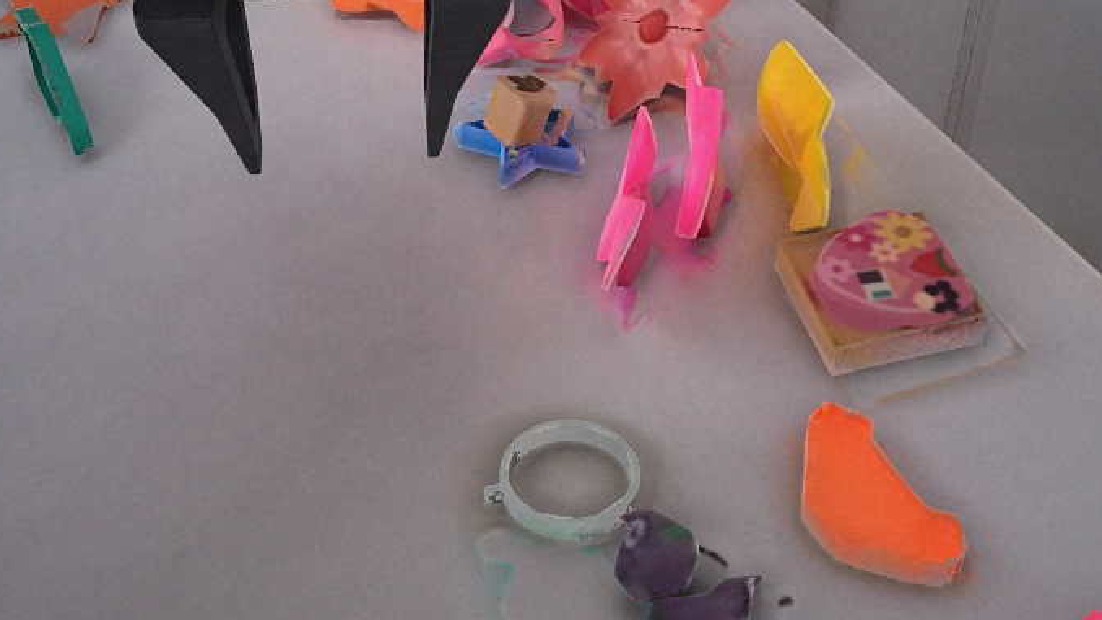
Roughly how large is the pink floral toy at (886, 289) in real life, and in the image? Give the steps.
True size ≈ 5.4 cm
Opposite edges: (799, 315), (959, 268)
Apparent size = sqrt((959 - 799)^2 + (315 - 268)^2) = 167 px
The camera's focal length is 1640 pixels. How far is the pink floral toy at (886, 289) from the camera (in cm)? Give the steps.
Depth = focal length * true size / apparent size = 1640 * 5.4 / 167 = 53.0 cm
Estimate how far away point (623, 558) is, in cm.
44.3
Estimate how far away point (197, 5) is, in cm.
41.4
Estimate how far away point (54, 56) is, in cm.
60.7
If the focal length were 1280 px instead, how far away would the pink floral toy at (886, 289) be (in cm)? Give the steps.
Depth = focal length * true size / apparent size = 1280 * 5.4 / 167 = 41.4 cm
